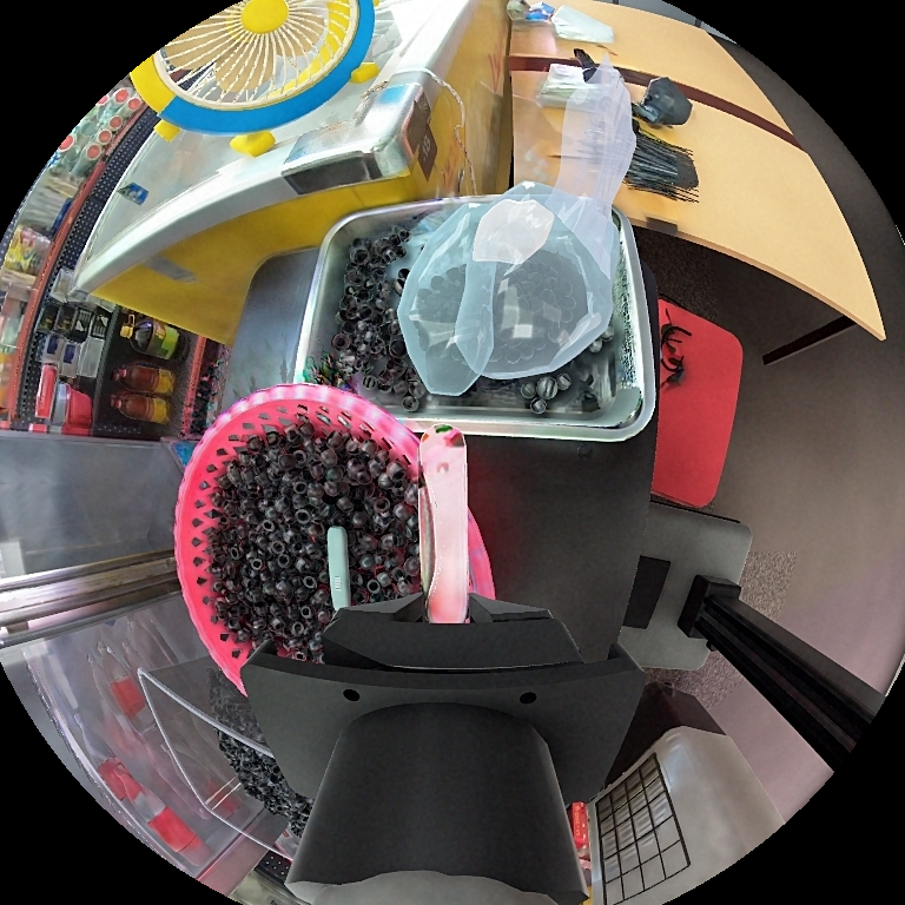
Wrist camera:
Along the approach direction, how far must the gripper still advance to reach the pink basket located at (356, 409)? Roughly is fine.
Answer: about 6 centimetres
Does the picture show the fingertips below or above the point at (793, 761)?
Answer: above
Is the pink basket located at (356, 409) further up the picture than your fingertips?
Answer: yes
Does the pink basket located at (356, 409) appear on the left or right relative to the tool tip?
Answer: left
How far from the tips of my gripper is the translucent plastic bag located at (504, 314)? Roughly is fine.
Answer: about 19 centimetres
